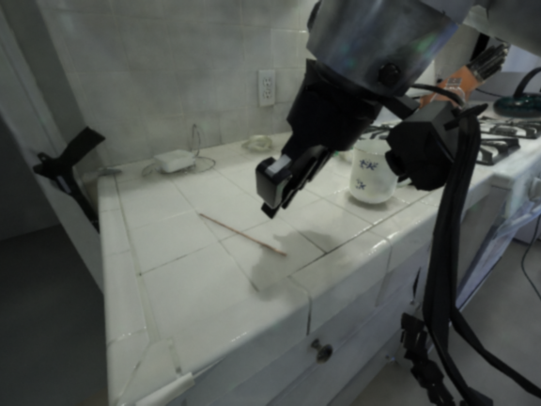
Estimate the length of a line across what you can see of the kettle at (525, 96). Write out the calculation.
Real size ≈ 18.0 cm
Edges: (525, 76), (525, 119)
Size in the image = 119 − 76 = 43 px
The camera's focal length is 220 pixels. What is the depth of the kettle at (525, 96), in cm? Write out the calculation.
Distance = focal length × real size / size in the image = 220 × 18.0 / 43 = 92.1 cm
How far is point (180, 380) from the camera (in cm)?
18.6
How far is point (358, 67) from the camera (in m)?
0.143
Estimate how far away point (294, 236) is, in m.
0.343
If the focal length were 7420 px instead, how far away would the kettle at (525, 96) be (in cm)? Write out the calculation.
Distance = focal length × real size / size in the image = 7420 × 18.0 / 43 = 3106.0 cm
